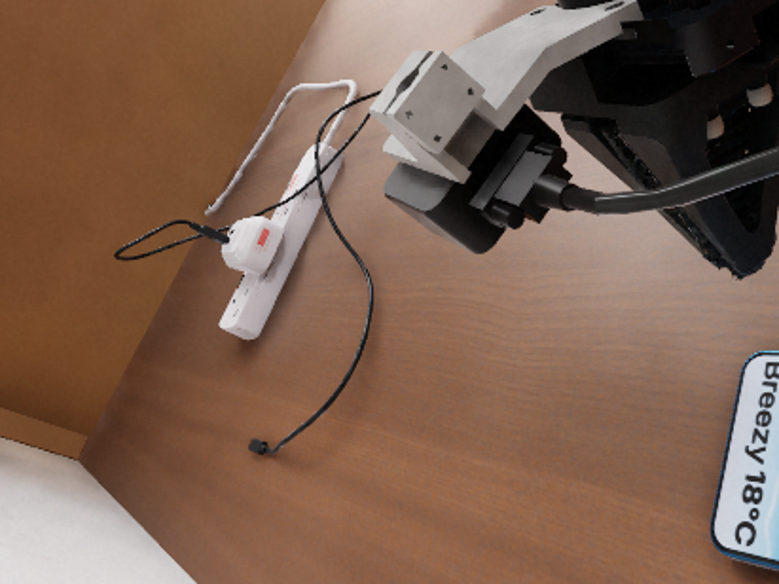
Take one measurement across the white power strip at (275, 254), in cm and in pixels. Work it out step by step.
Real size ≈ 16.2 cm
Endpoints: (235, 335), (311, 184)
Size in the image = √((311 − 235)² + (335 − 184)²) = 169 px
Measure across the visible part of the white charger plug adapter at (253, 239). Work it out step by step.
Real size ≈ 5.4 cm
Endpoints: (238, 269), (264, 218)
Size in the image = √((264 − 238)² + (269 − 218)²) = 57 px
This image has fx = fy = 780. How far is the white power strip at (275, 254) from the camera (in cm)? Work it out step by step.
Distance = focal length × real size ÷ size in the image = 780 × 16.2 ÷ 169 = 74.8 cm
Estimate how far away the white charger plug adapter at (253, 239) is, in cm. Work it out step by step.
Distance = focal length × real size ÷ size in the image = 780 × 5.4 ÷ 57 = 73.9 cm
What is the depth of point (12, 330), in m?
0.981
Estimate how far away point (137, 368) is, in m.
1.015
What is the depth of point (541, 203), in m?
0.191
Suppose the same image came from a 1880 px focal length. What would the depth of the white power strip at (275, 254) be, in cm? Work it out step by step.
Distance = focal length × real size ÷ size in the image = 1880 × 16.2 ÷ 169 = 180.2 cm
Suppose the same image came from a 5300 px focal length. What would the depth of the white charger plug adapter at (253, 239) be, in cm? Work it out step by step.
Distance = focal length × real size ÷ size in the image = 5300 × 5.4 ÷ 57 = 502.1 cm
